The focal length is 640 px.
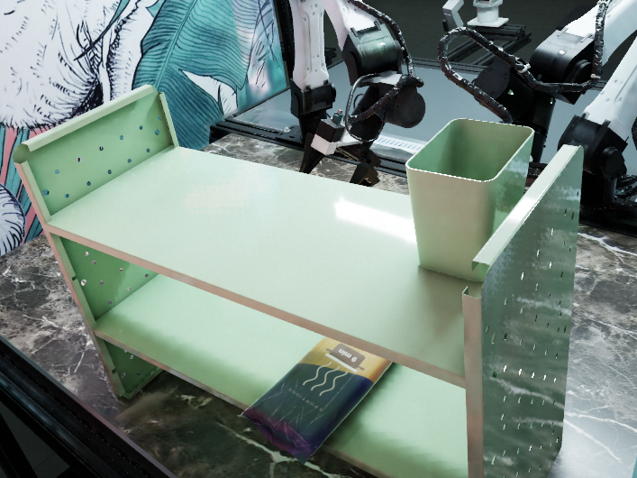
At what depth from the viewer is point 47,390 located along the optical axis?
90.7 centimetres

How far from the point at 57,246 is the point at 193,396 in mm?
260

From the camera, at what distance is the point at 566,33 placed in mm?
873

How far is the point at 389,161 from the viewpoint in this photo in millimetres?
1291

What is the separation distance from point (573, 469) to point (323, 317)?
358 mm

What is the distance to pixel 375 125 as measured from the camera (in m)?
1.04

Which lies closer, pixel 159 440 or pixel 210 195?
pixel 210 195

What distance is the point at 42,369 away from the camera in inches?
35.58

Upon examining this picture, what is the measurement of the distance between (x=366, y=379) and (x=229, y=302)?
0.23 m

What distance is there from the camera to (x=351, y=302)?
1.642 feet

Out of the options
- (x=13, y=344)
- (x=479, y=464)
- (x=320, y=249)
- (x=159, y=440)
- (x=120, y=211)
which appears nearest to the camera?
(x=479, y=464)

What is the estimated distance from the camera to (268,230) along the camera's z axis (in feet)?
1.99

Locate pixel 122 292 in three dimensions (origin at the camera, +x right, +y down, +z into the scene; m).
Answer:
(-0.243, 0.067, 0.799)

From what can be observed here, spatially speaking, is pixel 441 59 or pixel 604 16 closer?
pixel 441 59

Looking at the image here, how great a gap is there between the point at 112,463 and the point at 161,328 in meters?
0.19

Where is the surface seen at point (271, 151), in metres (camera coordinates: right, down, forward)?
(-0.103, -0.194, 1.413)

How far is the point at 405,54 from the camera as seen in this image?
3.412ft

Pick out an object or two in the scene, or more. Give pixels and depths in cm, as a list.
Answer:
- green shelf (341,272): 53.5 cm
